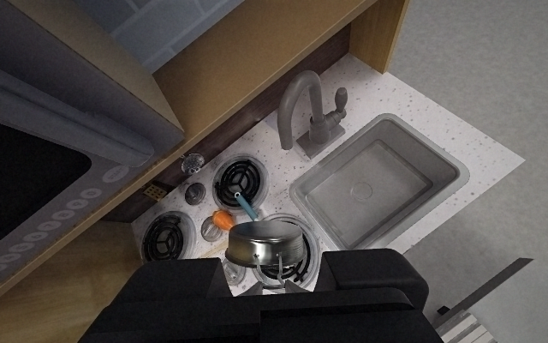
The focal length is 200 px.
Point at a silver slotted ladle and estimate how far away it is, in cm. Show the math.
Position in the image: (186, 165)
Edges: (181, 165), (203, 163)
Size in the image = sqrt((203 - 181)^2 + (165 - 163)^2) = 22 px
Physical size ≈ 4.7 cm
Distance = focal length * physical size / size in the image = 200 * 4.7 / 22 = 42.7 cm
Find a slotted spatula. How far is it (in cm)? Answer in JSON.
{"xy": [155, 188], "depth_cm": 41.7}
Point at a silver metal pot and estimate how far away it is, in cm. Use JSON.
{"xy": [247, 248], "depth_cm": 19.9}
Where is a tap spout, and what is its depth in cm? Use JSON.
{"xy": [312, 78], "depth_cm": 24.1}
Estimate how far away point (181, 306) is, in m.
0.04
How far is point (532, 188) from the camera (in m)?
0.77
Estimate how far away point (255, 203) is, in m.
0.40
